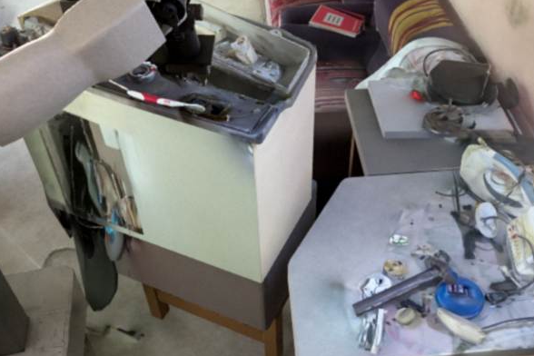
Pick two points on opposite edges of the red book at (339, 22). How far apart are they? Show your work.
Real size ≈ 24.1 cm
Edge pixels: (314, 14), (359, 29)
Size in pixels = √((359 - 314)² + (29 - 14)²) = 47 px
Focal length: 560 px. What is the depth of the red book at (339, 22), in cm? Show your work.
Distance = focal length · real size / size in pixels = 560 · 24.1 / 47 = 287.1 cm
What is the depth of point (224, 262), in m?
1.452
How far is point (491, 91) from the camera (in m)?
1.889
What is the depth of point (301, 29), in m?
2.705
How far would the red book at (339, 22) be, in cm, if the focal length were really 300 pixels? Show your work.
Distance = focal length · real size / size in pixels = 300 · 24.1 / 47 = 153.8 cm
